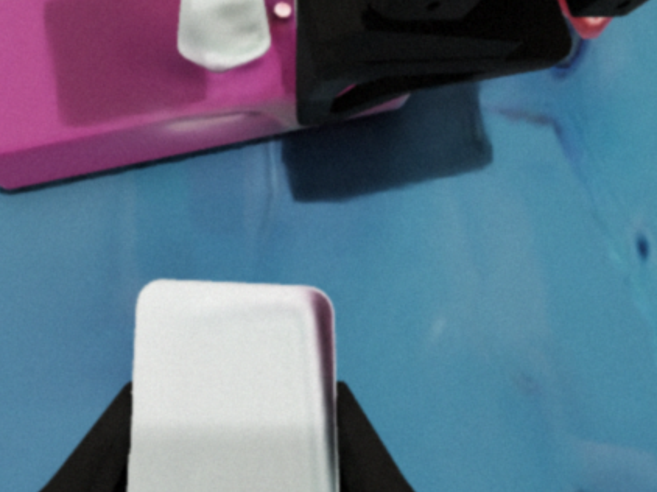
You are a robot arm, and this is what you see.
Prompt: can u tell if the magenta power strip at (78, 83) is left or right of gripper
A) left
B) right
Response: A

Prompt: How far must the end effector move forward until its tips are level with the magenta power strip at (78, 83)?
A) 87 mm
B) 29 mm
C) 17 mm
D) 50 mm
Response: A

